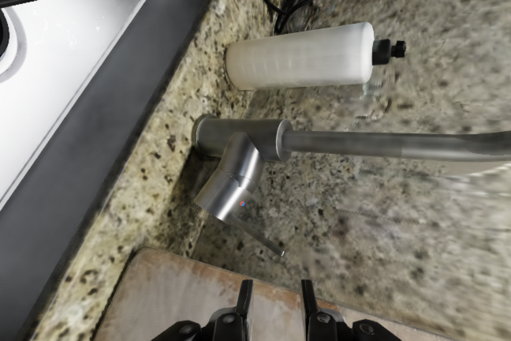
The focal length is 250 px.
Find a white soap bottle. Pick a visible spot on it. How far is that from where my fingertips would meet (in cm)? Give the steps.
Where the fingertips would meet: pixel (277, 294), depth ≈ 16.0 cm
White soap bottle: pixel (351, 63), depth ≈ 25.7 cm
Ahead = object depth − fingertip depth = 25.7 − 16.0 = 9.7 cm
Right of the fingertips ≈ 7.5 cm
Down from the fingertips ≈ -18.9 cm
Straight-line distance = √(ahead² + right² + down²) = √(9.7² + 7.5² + (-18.9)²) = 22.5 cm
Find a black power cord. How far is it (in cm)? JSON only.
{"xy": [300, 5], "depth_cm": 36.1}
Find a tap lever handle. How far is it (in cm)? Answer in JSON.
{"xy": [226, 189], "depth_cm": 24.1}
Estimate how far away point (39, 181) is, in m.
0.25
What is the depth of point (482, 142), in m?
0.18
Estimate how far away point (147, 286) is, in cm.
21.2
